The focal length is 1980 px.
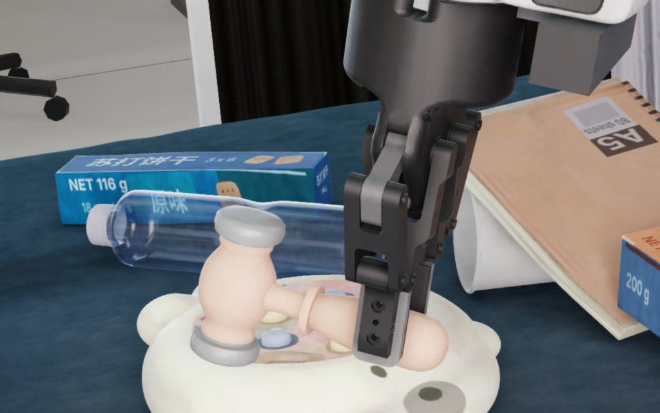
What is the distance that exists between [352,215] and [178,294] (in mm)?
463

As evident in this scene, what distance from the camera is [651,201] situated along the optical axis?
1322mm

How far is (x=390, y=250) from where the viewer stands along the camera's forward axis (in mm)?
827

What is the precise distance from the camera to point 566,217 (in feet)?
4.254

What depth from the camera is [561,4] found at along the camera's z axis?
795 millimetres

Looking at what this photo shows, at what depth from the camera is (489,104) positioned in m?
0.835

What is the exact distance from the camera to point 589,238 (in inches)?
50.59

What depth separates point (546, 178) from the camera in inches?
52.01

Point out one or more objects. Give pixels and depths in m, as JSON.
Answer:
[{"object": "hammer", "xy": [247, 290], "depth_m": 0.901}]

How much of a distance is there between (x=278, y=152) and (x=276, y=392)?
485mm

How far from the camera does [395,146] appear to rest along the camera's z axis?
2.724 ft

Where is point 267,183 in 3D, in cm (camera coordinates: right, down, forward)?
(-4.8, -1.8, 152.2)

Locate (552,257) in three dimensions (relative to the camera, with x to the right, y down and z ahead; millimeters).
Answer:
(142, 33, 1266)

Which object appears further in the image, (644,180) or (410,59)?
(644,180)

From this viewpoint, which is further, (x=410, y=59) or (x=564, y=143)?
(x=564, y=143)

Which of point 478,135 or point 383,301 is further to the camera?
point 478,135

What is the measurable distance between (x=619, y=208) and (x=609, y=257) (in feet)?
0.165

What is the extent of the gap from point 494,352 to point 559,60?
1.449ft
